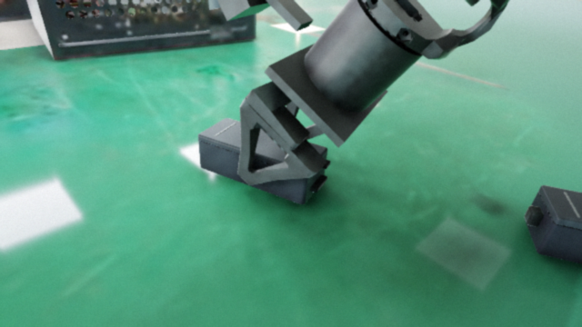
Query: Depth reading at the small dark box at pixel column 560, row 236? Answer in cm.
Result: approx. 25.2 centimeters
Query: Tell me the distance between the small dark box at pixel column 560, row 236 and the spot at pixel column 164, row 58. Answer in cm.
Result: approx. 55.8 centimeters
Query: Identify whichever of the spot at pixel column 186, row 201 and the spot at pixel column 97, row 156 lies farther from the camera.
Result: the spot at pixel column 97, row 156
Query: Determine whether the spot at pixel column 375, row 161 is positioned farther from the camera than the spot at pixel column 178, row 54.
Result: no
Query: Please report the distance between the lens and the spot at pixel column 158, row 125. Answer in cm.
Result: approx. 39.4 centimeters
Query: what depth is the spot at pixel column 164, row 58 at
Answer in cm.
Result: approx. 59.1 centimeters
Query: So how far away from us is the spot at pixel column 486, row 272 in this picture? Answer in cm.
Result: approx. 24.6 centimeters
